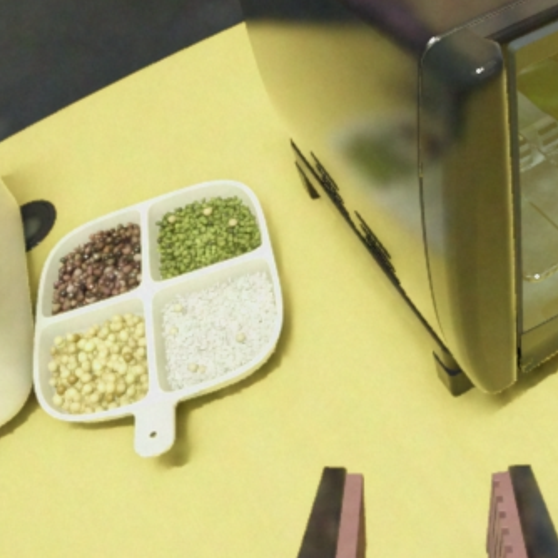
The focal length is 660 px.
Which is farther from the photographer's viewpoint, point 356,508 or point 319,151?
point 319,151

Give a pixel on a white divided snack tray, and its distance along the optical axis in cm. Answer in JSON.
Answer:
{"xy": [139, 303], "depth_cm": 40.7}

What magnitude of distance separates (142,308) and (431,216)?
24.3 centimetres

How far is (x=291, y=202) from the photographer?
44.5cm

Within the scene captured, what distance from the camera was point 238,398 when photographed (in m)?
0.364

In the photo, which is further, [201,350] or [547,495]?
[201,350]

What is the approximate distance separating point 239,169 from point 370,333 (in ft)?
0.587

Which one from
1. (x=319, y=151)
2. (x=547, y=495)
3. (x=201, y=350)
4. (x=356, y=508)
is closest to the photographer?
(x=356, y=508)

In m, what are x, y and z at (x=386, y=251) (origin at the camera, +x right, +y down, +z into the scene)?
(0.048, -0.012, 0.291)

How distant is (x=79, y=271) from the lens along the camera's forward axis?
0.440 meters

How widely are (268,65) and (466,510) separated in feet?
0.825

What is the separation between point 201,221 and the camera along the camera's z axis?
0.443 meters

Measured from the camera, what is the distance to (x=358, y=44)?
211mm

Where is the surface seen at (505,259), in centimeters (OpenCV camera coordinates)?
(7.7, -0.6, 21.7)

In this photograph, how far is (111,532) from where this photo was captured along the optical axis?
33.5 cm

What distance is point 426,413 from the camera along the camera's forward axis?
32.5 centimetres

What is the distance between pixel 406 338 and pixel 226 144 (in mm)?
230

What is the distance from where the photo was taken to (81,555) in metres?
0.331
